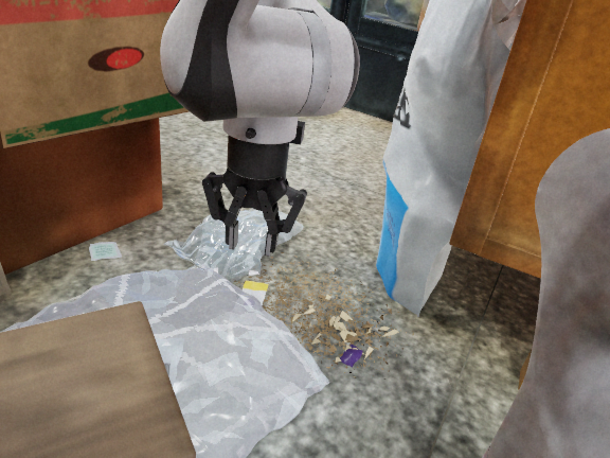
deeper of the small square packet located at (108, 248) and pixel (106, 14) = small square packet located at (108, 248)
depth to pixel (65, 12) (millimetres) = 473
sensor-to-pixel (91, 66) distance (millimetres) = 519
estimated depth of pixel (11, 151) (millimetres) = 590
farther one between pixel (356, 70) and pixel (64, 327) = pixel (356, 70)
